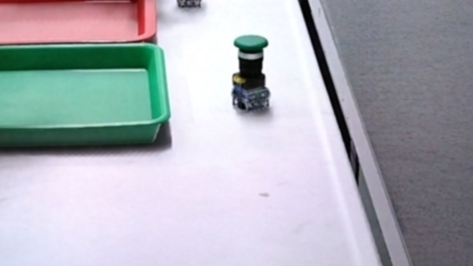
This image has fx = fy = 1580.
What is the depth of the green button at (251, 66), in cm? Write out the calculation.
Actual size: about 8.5 cm
Edges: (251, 34), (251, 112)
Size in the image = 112 - 34 = 78 px
Depth = focal length * actual size / size in the image = 1580 * 8.5 / 78 = 172.2 cm
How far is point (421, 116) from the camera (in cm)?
144.8
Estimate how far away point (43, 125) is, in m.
1.607
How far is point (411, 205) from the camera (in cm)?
127.2
